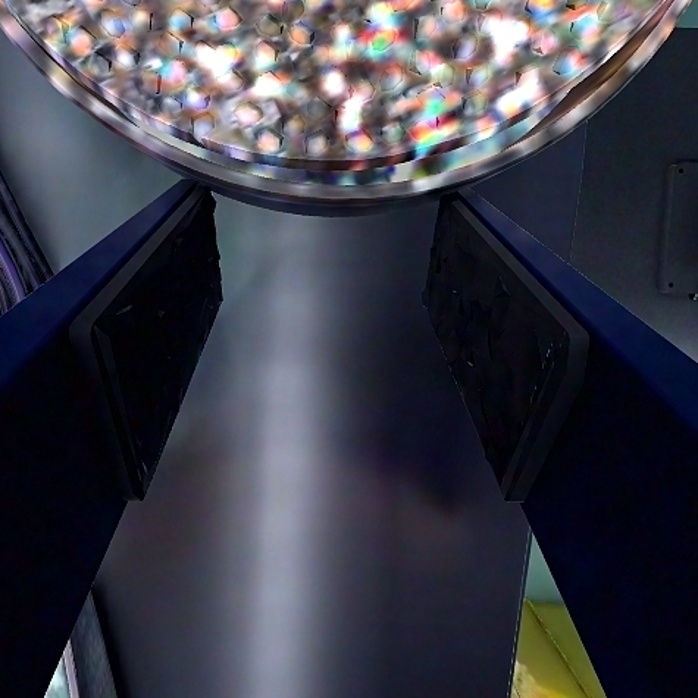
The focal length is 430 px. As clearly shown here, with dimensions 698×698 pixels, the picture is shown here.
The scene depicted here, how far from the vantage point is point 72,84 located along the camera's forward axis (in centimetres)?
6.3

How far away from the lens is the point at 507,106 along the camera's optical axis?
0.210 feet

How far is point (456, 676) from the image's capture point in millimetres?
201

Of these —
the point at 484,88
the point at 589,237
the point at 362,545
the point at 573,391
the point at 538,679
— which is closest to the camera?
the point at 573,391

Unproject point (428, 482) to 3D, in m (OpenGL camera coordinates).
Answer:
(0.032, -0.053, -0.183)

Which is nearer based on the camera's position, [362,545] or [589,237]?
[362,545]

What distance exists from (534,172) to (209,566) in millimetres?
204

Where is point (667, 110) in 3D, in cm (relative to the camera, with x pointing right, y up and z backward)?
(41.7, 31.6, -55.2)

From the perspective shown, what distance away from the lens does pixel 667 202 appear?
0.567 meters

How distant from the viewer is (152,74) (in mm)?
61

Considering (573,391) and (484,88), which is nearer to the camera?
(573,391)

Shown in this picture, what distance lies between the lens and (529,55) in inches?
2.48

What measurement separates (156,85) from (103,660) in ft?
0.688

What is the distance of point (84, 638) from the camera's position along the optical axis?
167 millimetres

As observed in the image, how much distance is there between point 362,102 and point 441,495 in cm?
15.9

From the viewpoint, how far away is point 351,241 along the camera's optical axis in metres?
0.162

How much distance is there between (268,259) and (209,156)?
0.249ft

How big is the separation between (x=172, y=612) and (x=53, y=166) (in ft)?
0.597

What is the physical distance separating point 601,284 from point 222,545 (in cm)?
59.3

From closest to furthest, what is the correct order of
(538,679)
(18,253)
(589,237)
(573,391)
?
1. (573,391)
2. (18,253)
3. (589,237)
4. (538,679)

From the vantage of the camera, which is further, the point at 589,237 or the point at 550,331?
the point at 589,237

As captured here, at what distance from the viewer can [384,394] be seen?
174 millimetres

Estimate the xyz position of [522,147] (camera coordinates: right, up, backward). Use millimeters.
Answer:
(29, 35, -71)
